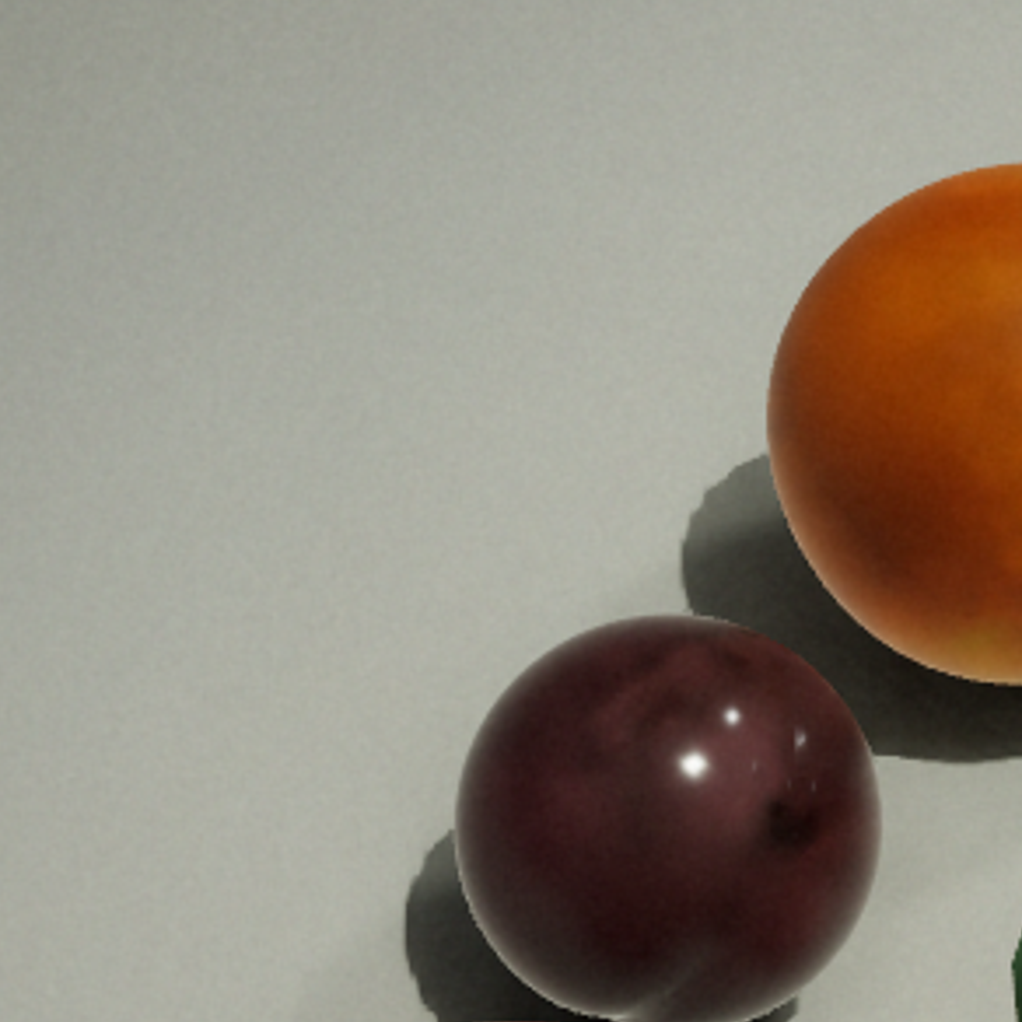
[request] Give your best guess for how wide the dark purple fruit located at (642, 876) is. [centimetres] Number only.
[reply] 5.0
